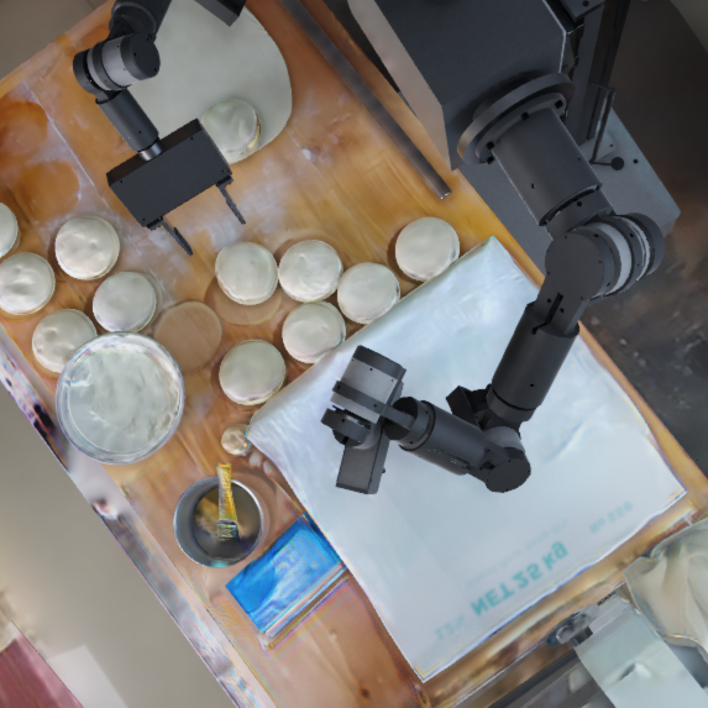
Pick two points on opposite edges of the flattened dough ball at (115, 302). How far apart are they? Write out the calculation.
Physical span: about 10.0 cm
Edge pixels: (92, 302), (155, 302)
Span in the image = 155 - 92 = 63 px
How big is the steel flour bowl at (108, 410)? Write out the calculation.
Physical span: about 20.6 cm
Edge pixels: (120, 331), (120, 464)
Span in the image = 464 - 331 = 133 px
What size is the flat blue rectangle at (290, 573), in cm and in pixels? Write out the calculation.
Physical span: about 16.8 cm
Edge pixels: (246, 613), (327, 540)
Span in the image = sqrt((327 - 246)^2 + (613 - 540)^2) = 109 px
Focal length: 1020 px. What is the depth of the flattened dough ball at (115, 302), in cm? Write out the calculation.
Depth = focal length * physical span / span in the image = 1020 * 10.0 / 63 = 161.9 cm
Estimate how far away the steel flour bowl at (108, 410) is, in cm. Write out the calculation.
Depth = focal length * physical span / span in the image = 1020 * 20.6 / 133 = 158.0 cm
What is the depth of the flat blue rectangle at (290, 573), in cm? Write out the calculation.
Depth = focal length * physical span / span in the image = 1020 * 16.8 / 109 = 157.2 cm
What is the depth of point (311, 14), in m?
1.706
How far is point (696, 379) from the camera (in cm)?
235.7
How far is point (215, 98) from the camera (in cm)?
169.2
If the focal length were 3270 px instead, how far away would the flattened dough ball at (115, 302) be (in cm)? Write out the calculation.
Depth = focal length * physical span / span in the image = 3270 * 10.0 / 63 = 519.0 cm
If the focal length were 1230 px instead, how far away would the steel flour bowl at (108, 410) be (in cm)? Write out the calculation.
Depth = focal length * physical span / span in the image = 1230 * 20.6 / 133 = 190.5 cm
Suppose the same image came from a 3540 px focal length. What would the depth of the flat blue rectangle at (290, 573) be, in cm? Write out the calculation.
Depth = focal length * physical span / span in the image = 3540 * 16.8 / 109 = 545.6 cm
